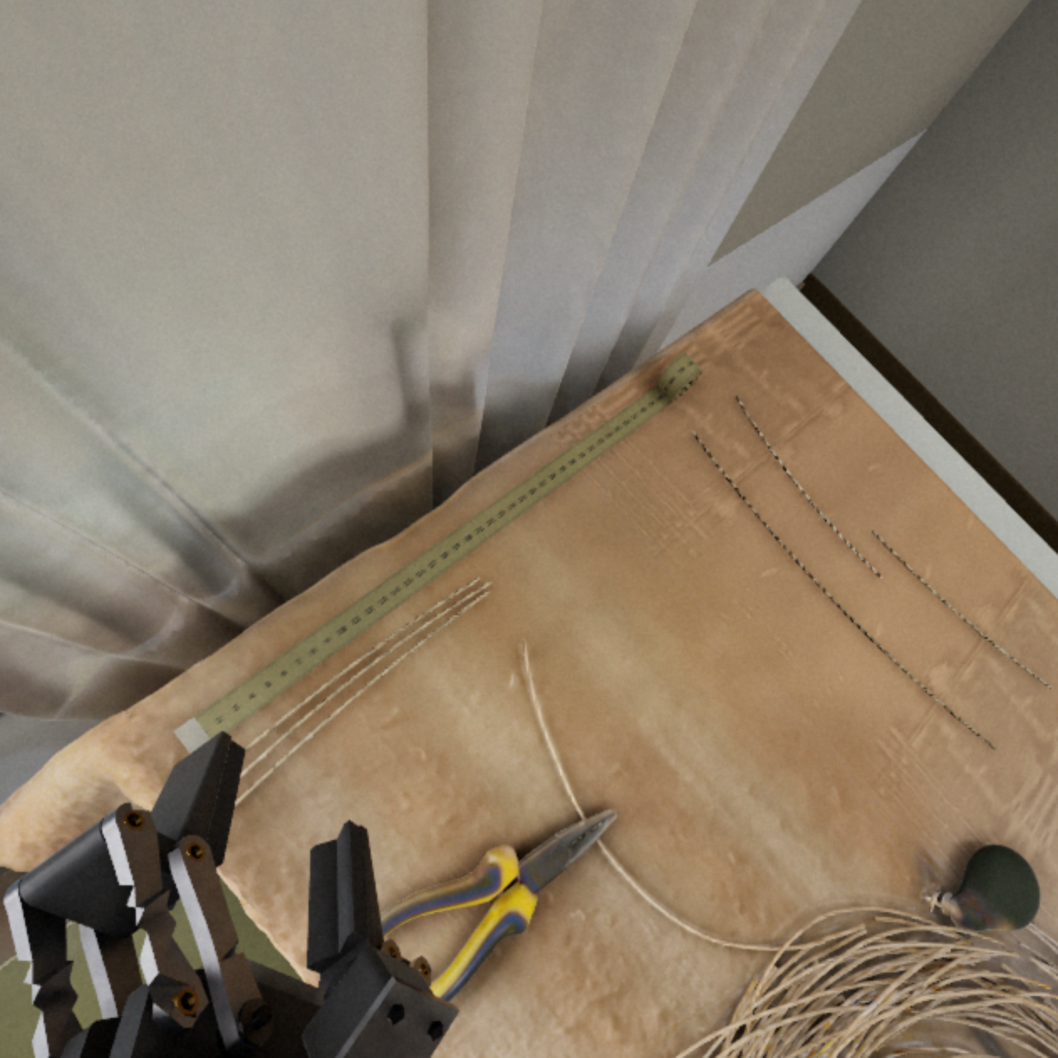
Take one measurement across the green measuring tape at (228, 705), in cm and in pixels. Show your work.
Real size ≈ 42.3 cm
Edge pixels: (184, 744), (697, 364)
Size in pixels = √((697 - 184)² + (744 - 364)²) = 638 px
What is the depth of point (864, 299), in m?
1.381
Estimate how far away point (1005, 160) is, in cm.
104.2
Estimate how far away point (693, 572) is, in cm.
38.8
